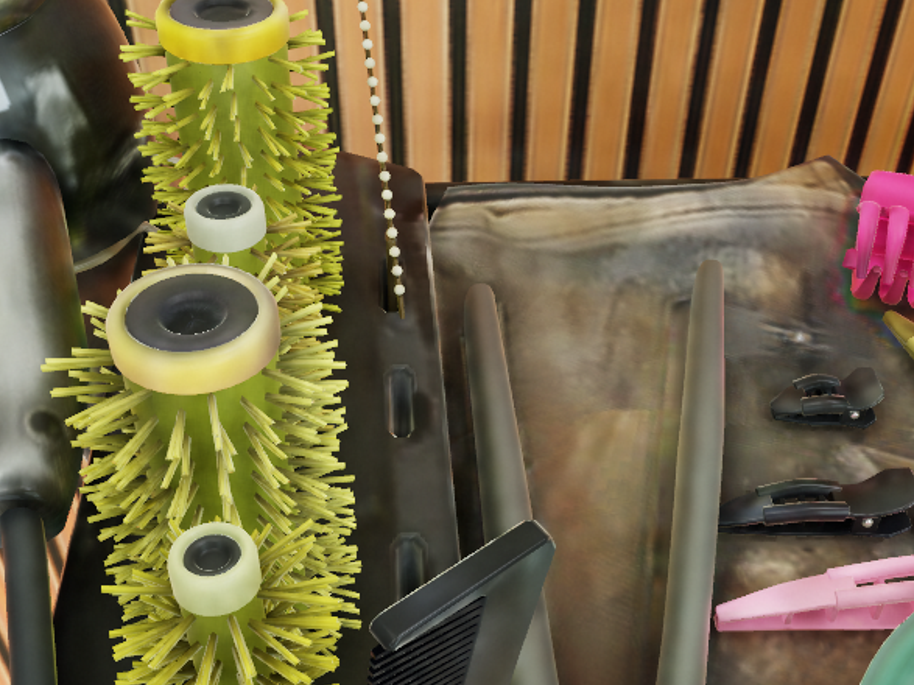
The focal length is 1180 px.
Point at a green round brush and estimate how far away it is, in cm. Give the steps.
Position in the image: (248, 56)
Endpoints: (148, 144), (336, 135)
Size in the image = sqrt((336 - 148)**2 + (144 - 135)**2) = 188 px
Physical size ~ 5.0 cm
Distance from the camera = focal length * physical size / size in the image = 1180 * 5.0 / 188 = 31.4 cm
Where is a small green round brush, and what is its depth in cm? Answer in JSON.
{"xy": [217, 626], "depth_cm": 18.3}
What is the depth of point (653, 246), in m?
0.423
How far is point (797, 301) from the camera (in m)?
0.421
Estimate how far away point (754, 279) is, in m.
0.423
